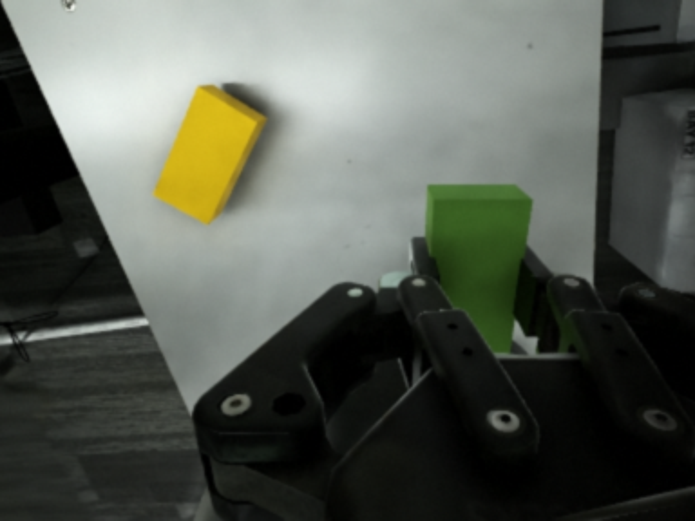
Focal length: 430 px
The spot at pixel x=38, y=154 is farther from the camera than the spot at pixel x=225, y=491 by 25.4 in.
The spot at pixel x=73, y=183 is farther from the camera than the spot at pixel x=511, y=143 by 37.3 in.
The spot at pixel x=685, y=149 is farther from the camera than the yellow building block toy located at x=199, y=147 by 21.1 in.
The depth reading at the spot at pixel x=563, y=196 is 9.5 in.
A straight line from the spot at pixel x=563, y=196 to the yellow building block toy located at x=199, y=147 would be 8.0 in long.
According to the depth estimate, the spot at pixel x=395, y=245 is 10.4 in from the camera.
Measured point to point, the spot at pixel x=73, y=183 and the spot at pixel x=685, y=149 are 55.4 in apart.
